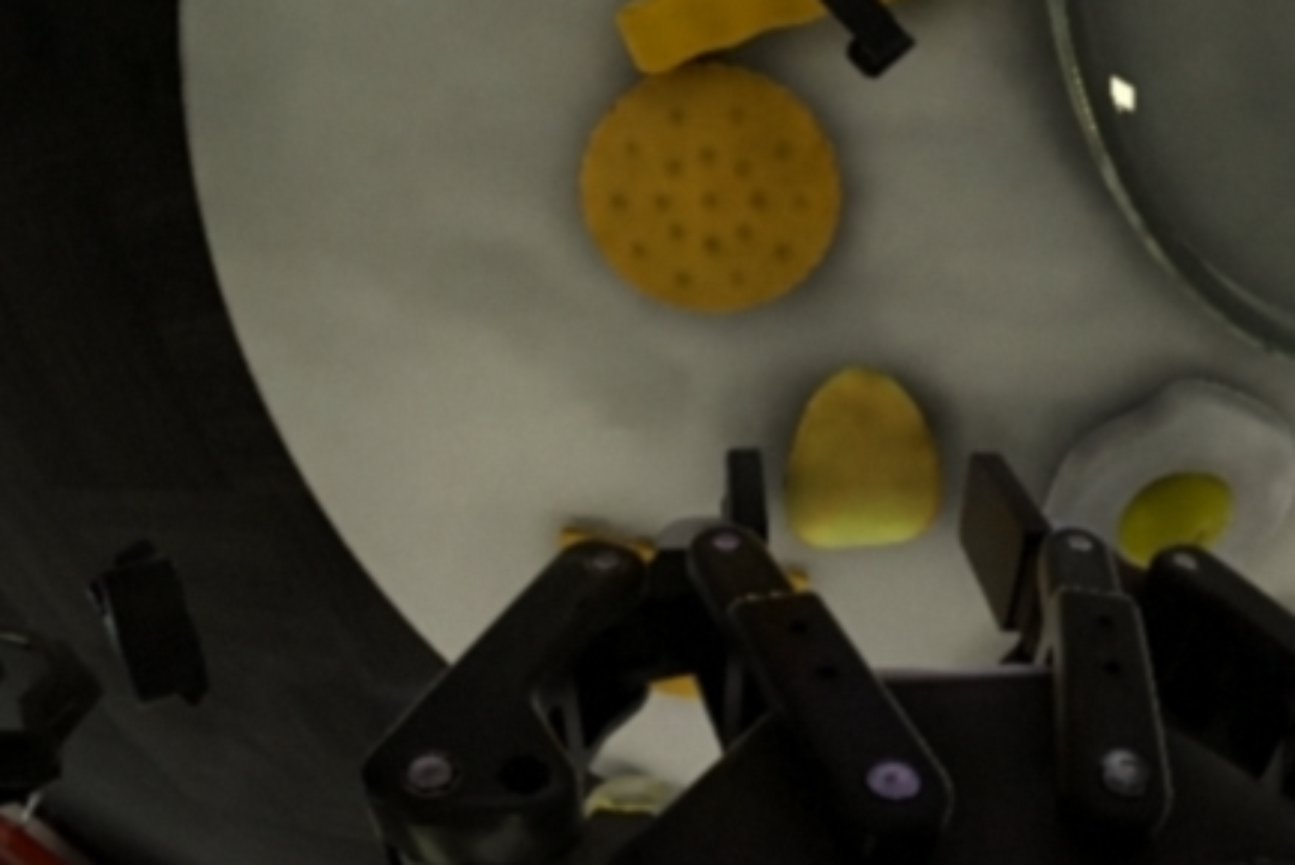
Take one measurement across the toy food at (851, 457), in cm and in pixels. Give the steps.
True size ~ 3.1 cm
Opposite edges: (790, 457), (939, 457)
Apparent size = 939 - 790 = 149 px
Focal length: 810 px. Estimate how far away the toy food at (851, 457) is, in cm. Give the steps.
Depth = focal length * true size / apparent size = 810 * 3.1 / 149 = 16.9 cm
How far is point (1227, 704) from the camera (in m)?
0.106
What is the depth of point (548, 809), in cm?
7.7
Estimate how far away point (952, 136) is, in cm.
12.9
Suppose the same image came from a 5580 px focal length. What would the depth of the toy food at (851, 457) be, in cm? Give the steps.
Depth = focal length * true size / apparent size = 5580 * 3.1 / 149 = 116.1 cm
